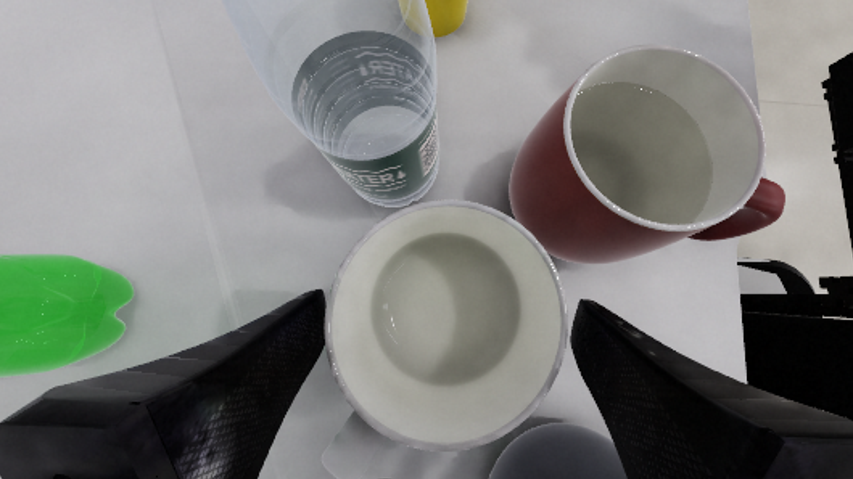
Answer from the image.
depth order the white cup located at (441,280) vs the water bottle located at (314,37) - farther	The white cup
the white cup located at (441,280) breadth	3.1 inches
